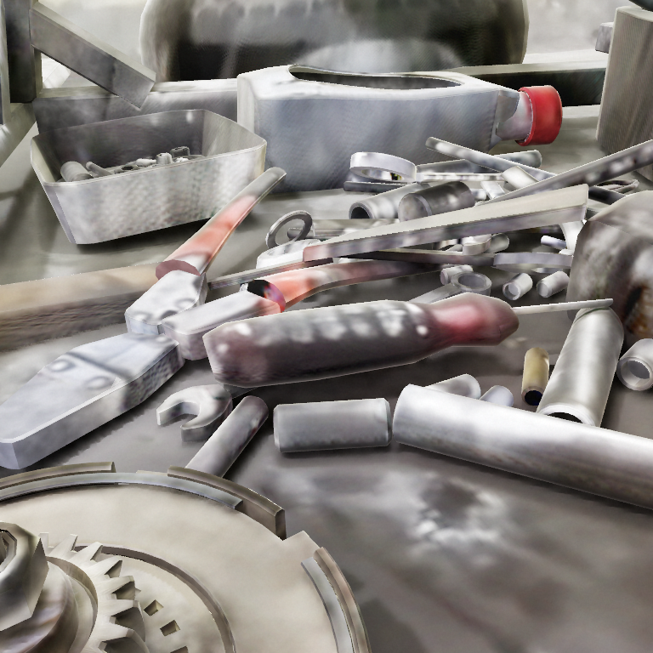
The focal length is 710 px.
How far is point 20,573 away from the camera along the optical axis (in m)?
0.108

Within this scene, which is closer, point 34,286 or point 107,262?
point 34,286

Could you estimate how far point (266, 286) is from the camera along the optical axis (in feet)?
0.971

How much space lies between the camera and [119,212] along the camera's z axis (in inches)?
15.19

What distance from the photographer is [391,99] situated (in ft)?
1.550

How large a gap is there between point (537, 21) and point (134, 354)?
3.309 feet

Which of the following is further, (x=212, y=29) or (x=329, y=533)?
(x=212, y=29)

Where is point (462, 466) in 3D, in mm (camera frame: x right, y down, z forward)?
(44, 45, 232)

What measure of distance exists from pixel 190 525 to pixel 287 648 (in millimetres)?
41

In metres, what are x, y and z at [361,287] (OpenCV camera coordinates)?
(0.017, -0.019, 0.353)

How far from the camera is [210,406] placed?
0.826 ft

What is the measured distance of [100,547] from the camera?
0.440 feet

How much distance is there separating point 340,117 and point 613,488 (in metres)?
0.330

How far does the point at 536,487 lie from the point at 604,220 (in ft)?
0.401

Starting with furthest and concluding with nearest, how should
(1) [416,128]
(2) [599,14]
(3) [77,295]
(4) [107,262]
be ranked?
(2) [599,14] → (1) [416,128] → (4) [107,262] → (3) [77,295]

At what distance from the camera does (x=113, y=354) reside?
0.893 ft

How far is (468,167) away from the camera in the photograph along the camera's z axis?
42.5 centimetres
